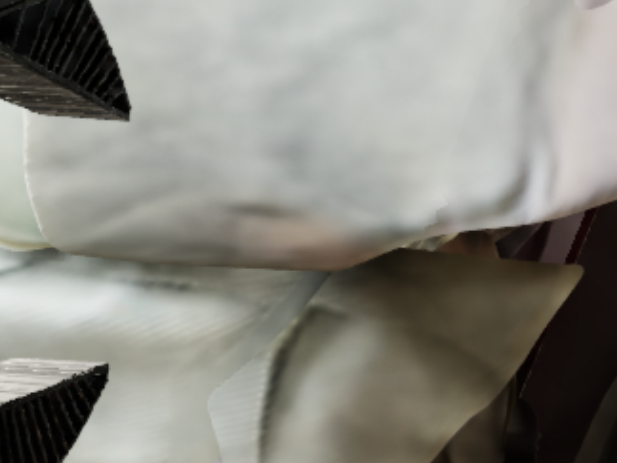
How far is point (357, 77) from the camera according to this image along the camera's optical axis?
0.771 feet

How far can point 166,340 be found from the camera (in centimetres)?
26.4

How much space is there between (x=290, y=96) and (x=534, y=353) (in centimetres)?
47.7

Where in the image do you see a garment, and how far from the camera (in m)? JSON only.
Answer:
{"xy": [374, 406], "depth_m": 0.243}

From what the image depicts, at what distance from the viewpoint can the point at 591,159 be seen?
8.53 inches

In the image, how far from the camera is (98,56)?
173 mm

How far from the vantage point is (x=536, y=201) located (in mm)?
217

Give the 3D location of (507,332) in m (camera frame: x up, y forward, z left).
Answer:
(-0.035, 0.246, -0.070)

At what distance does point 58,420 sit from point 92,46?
0.287 ft

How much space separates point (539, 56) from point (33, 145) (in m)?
0.176

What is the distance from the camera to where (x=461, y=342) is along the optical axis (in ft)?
0.795

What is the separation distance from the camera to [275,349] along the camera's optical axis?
9.50 inches

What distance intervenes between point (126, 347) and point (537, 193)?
15.4 cm

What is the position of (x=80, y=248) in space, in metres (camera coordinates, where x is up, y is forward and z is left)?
(-0.005, 0.238, 0.075)

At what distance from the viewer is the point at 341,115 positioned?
0.234m
